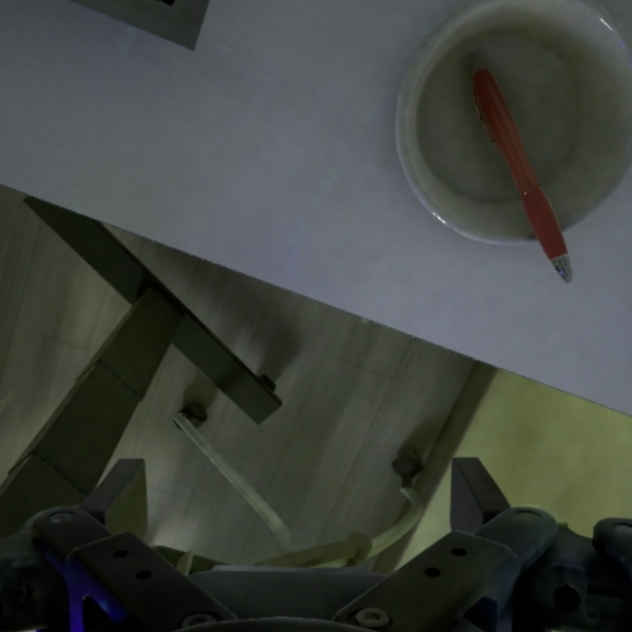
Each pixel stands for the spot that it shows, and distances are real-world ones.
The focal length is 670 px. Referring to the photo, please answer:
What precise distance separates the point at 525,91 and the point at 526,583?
327 mm

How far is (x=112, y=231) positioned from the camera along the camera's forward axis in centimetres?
128.9

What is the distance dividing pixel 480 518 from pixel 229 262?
305 mm

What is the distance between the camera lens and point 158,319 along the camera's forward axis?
3.828 ft

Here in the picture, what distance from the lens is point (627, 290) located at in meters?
0.44

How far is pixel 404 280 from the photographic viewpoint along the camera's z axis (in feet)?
1.44

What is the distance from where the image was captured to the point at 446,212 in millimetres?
366

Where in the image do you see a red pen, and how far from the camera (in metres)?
(504,139), 0.365 metres

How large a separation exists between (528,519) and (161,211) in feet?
1.09

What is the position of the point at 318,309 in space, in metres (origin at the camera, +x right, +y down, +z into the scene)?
(0.005, -0.013, 1.345)

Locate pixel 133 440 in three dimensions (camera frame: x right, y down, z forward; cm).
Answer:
(-39.2, 26.8, 143.2)

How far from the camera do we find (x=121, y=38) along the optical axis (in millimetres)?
389

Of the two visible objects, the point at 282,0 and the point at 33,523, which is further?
the point at 282,0

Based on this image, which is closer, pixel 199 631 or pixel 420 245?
pixel 199 631

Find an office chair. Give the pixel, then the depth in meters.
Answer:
[351, 557], 1.075 meters

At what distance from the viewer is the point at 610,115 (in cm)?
36.8

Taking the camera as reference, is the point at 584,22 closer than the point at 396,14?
Yes

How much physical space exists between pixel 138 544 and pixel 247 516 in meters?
1.44

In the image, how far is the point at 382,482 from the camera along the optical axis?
1.47 m
